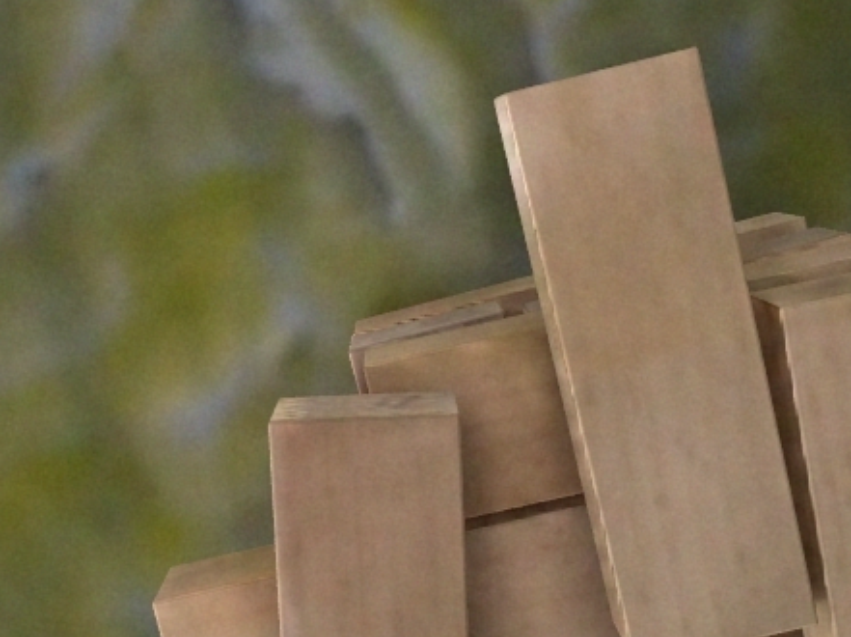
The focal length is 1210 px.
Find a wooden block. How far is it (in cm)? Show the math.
Position in the image: (379, 468)
Endpoints: (274, 538), (464, 530)
Span in pixels = sqrt((464 - 274)^2 + (538 - 530)^2) = 190 px
True span: about 2.4 cm
Distance from the camera = focal length * true span / span in pixels = 1210 * 2.4 / 190 = 15.3 cm
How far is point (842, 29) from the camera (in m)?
0.205
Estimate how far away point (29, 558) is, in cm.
21.6
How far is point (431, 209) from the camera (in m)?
0.209
